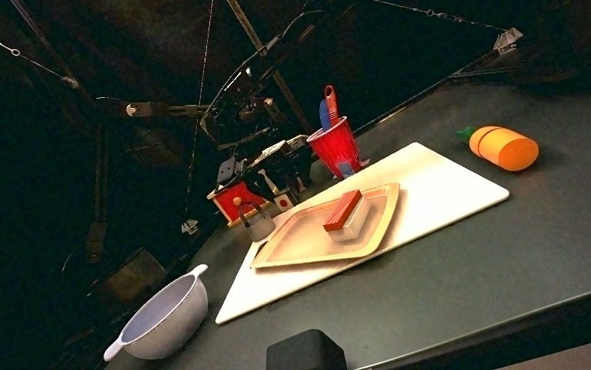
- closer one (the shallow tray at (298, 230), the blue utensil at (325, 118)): The shallow tray
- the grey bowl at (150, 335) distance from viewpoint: 31.6cm
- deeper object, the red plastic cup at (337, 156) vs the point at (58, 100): The point at (58, 100)
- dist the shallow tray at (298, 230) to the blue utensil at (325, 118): 28.9cm
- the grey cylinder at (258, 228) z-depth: 50.4cm
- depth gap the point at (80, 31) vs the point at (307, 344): 68.2cm
